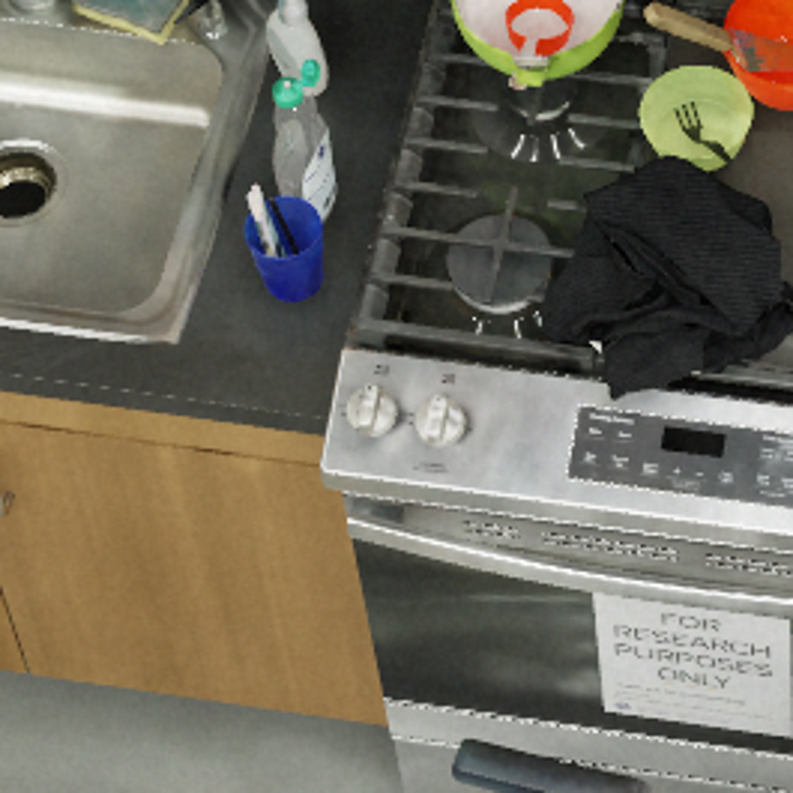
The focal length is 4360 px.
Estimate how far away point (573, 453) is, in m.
4.451
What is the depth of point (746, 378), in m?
4.452
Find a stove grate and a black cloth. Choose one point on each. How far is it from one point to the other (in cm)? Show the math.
Stove grate: pixel (384, 261), depth ≈ 454.8 cm
Black cloth: pixel (656, 285), depth ≈ 447.3 cm
Gap across the image ≈ 29.0 cm
Depth gap = 454.8 - 447.3 = 7.5 cm
Total distance = sqrt(gap across the image^2 + depth gap^2) = sqrt(29.0^2 + 7.5^2) = 30.0 cm
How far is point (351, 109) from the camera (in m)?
4.765
